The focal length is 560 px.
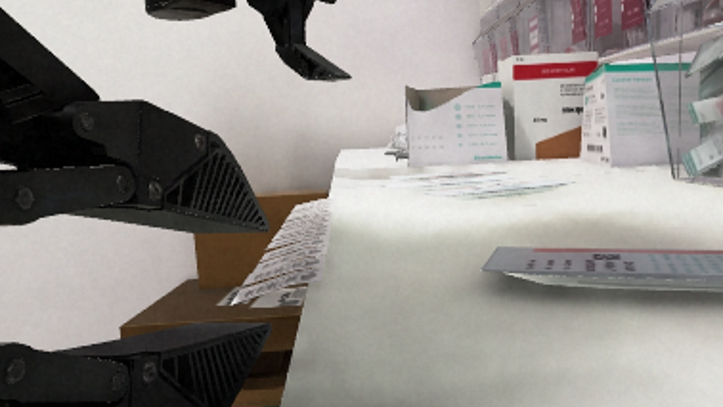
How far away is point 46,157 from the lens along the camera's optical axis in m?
0.129

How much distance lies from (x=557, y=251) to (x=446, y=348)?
0.081 m

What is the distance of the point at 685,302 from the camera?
159 millimetres

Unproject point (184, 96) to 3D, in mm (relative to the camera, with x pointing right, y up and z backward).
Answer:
(-517, 321, -1783)

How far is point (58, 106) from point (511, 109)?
793 millimetres

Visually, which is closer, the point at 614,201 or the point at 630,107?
the point at 614,201

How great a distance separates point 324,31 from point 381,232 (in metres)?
1.556

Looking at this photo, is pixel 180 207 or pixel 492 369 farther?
pixel 180 207

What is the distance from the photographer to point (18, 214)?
0.335 ft

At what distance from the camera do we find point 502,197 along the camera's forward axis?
0.416 metres

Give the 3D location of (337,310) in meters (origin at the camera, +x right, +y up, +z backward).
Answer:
(-0.007, -0.034, -0.182)

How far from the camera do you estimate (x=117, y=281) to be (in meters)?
1.848

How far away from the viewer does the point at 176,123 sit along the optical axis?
14.8 cm

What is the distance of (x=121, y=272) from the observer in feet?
6.051

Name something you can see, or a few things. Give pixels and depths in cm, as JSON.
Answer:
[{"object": "open white box", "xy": [448, 125], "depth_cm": 80.7}, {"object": "flat rectangular medical packet", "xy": [647, 262], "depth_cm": 17.6}, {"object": "tilting wall bin", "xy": [614, 8], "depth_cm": 85.0}]

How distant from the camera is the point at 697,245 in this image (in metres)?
0.228

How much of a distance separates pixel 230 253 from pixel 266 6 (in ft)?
3.797

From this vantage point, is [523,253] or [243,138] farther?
[243,138]
